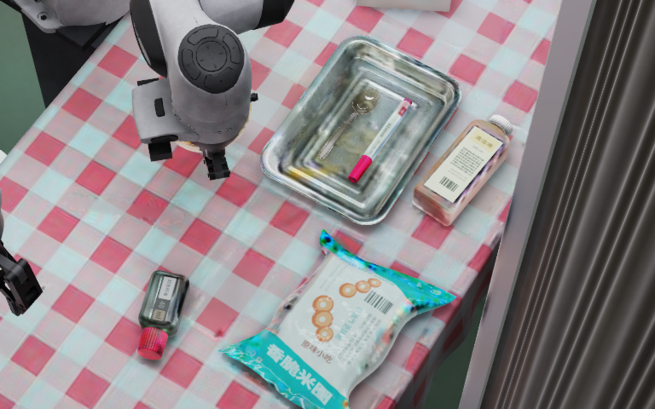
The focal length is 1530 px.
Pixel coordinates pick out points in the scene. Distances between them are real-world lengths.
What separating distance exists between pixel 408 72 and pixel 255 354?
459 millimetres

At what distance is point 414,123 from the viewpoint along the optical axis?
2.031 meters

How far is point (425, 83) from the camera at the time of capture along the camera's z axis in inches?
80.89

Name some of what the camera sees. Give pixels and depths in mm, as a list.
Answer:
- spoon [370,101]: 2045 mm
- black bottle [164,314]: 1851 mm

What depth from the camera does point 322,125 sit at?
6.646 feet

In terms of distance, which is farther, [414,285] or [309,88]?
[309,88]

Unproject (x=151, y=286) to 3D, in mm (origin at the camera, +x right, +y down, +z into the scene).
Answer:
(-215, 100, 1870)

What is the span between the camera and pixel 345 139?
6.617 ft

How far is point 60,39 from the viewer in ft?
7.003

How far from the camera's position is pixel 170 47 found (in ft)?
5.247

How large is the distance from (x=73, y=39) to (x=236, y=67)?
1.819 feet

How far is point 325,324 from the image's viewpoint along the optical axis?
1.838m

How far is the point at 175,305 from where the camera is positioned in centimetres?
185.8

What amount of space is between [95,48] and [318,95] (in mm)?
313

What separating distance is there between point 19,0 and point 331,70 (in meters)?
0.442

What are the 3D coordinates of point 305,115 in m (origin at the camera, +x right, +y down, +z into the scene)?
(-0.029, -0.117, 2.023)

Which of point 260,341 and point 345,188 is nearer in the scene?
point 260,341

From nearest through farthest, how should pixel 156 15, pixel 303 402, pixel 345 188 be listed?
1. pixel 156 15
2. pixel 303 402
3. pixel 345 188
